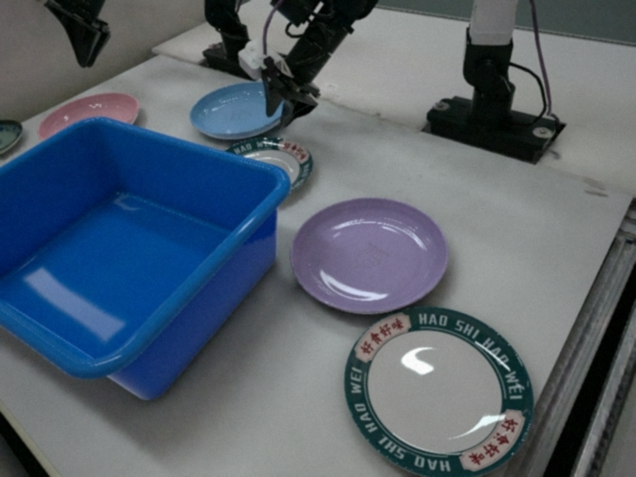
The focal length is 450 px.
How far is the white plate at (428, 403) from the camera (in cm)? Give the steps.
Real size ≈ 18.1 cm
Edges: (344, 391), (533, 391)
Apparent size = 533 - 344 = 189 px
Distance from the camera = focal length × real size / apparent size = 450 × 18.1 / 189 = 43.1 cm
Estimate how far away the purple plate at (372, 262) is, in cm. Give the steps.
Real size ≈ 19.9 cm
Edges: (289, 255), (448, 255)
Apparent size = 448 - 289 = 159 px
Distance from the camera = focal length × real size / apparent size = 450 × 19.9 / 159 = 56.3 cm
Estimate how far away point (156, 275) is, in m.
0.609
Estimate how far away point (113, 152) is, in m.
0.708
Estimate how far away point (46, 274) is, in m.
0.632
